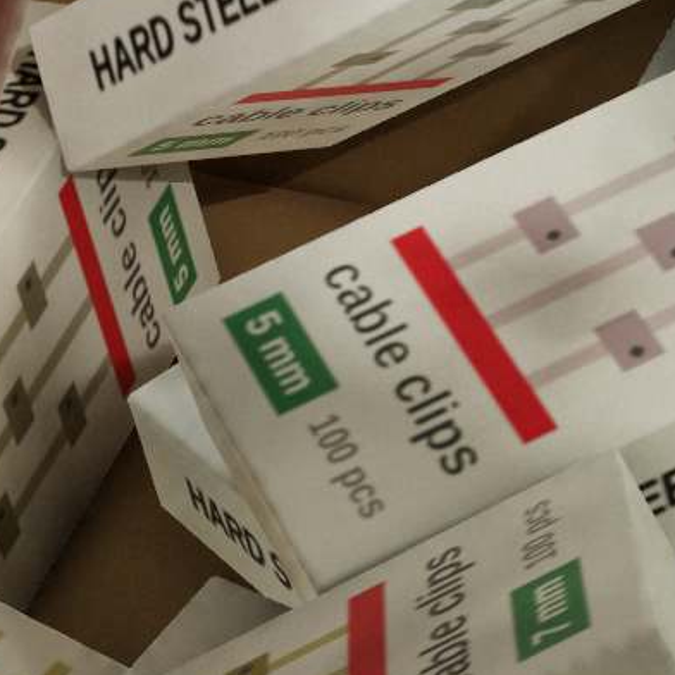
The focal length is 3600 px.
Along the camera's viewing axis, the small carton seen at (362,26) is 533 millimetres out.
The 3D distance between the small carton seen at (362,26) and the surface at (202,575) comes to 108 millimetres.
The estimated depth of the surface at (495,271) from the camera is 499 millimetres.
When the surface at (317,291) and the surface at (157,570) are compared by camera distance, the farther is the surface at (157,570).
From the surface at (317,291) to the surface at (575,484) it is 67 millimetres.
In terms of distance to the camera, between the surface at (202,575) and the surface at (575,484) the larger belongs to the surface at (202,575).
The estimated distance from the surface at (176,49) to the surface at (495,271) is 85 millimetres.
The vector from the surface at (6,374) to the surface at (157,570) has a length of 45 millimetres.
